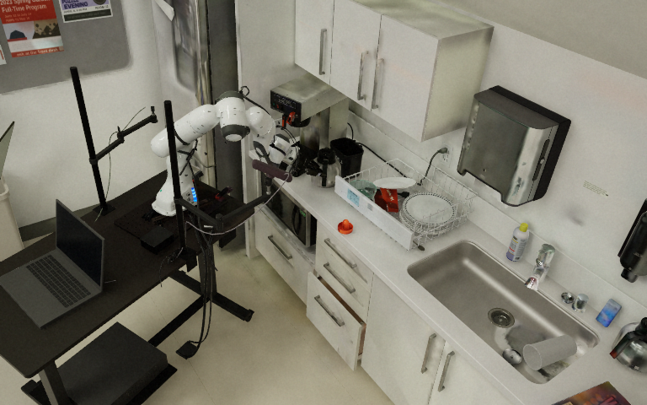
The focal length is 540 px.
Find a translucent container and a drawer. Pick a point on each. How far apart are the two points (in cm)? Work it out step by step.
Translucent container: pixel (564, 349), depth ≈ 215.1 cm
Drawer: pixel (355, 295), depth ≈ 266.4 cm
Gap in the image plane ≈ 81.2 cm
Depth gap = 266.4 - 215.1 = 51.3 cm
Straight-line distance = sqrt(gap in the image plane^2 + depth gap^2) = sqrt(81.2^2 + 51.3^2) = 96.0 cm
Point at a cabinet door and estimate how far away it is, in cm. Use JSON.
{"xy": [318, 22], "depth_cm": 269.6}
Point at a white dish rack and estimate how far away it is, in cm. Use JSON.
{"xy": [374, 217], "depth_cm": 255.7}
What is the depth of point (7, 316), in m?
2.035
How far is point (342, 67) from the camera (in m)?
2.652
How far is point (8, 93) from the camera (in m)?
3.158
